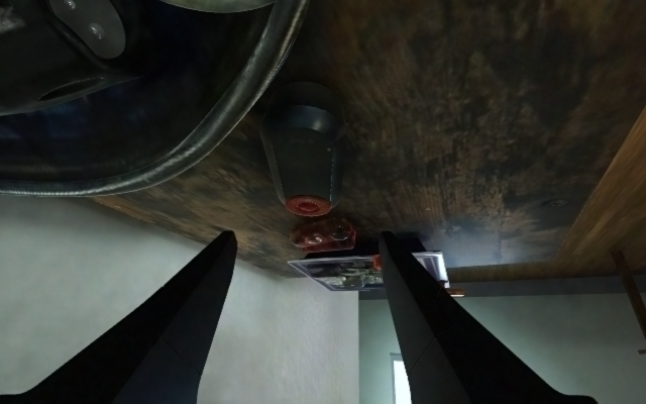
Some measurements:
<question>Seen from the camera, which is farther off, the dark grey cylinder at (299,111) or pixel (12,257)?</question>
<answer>pixel (12,257)</answer>
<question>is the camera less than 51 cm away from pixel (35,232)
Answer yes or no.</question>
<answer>yes</answer>
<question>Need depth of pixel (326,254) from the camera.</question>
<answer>30.9 cm</answer>
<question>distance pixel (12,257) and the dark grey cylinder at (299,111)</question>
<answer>22.7 cm</answer>
